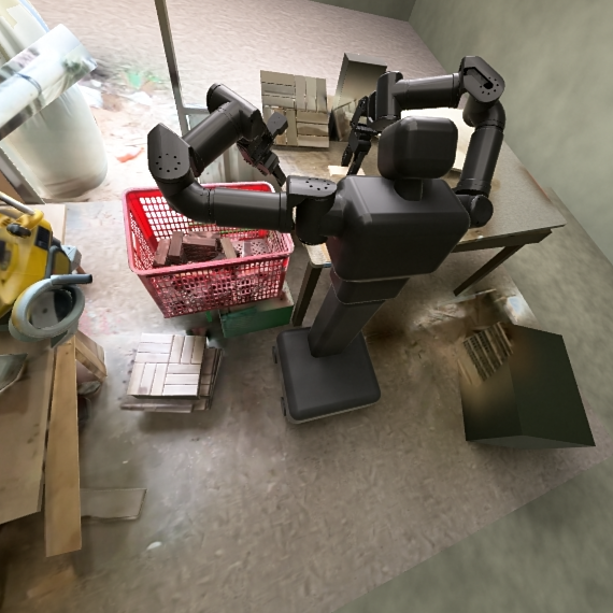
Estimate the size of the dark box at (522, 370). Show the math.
Physical size ≈ 69.7 cm
Edges: (517, 324), (531, 449)
Size in pixels = √((531 - 517)² + (449 - 324)²) = 126 px
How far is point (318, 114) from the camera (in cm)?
133.2
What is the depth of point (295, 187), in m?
0.614
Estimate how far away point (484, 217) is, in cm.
78.8
